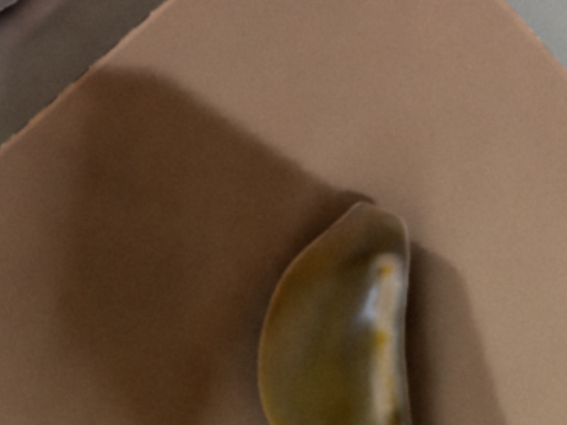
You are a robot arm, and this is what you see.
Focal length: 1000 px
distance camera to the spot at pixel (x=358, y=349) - 0.096 metres.
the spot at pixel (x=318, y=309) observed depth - 0.096 metres.
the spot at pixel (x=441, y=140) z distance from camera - 0.102 metres.
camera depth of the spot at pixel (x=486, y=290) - 0.102 metres.
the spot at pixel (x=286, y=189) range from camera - 0.103 metres.
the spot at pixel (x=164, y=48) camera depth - 0.104 metres.
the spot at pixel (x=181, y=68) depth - 0.104 metres.
